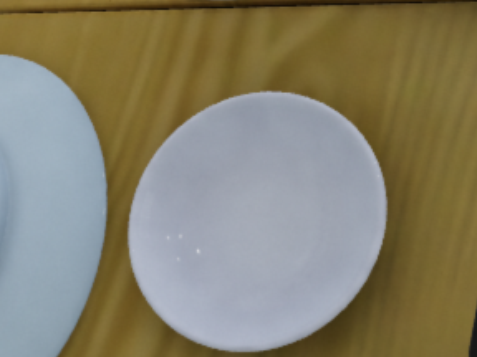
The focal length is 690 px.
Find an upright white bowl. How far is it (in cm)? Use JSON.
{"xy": [267, 253], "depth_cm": 25.6}
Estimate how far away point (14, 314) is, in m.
0.30
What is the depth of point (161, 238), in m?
0.27
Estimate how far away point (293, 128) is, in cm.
25.1
